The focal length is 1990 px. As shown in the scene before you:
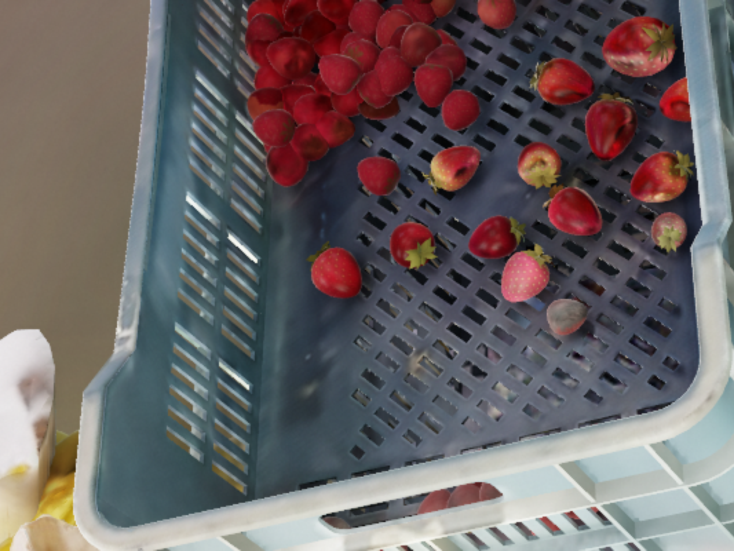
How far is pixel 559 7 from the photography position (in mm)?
1371

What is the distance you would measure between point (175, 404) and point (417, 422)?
15.4 centimetres

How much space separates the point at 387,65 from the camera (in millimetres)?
1364

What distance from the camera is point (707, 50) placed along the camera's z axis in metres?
1.096

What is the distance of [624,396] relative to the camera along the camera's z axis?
119.1cm

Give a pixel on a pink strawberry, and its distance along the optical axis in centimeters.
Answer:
[526,276], 123.9 centimeters

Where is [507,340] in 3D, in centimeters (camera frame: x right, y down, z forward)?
(11.2, 5.2, 157.9)

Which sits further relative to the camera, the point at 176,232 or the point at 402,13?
the point at 402,13

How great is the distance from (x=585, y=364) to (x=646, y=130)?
29.9cm

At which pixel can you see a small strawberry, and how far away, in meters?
(667,225), 1.210 meters

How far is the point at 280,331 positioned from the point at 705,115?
38.5cm

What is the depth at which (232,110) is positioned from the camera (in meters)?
1.389

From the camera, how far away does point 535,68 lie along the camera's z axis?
1.356 meters

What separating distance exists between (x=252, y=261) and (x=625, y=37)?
29.6 cm

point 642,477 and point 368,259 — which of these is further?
point 368,259

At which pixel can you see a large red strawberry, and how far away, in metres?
(649, 51), 1.273 metres

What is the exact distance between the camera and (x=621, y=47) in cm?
127.7

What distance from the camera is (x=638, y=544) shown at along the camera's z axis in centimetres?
107.3

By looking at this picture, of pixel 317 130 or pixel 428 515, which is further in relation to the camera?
pixel 317 130

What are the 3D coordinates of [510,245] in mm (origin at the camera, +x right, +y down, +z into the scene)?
(92, -19, 1270)
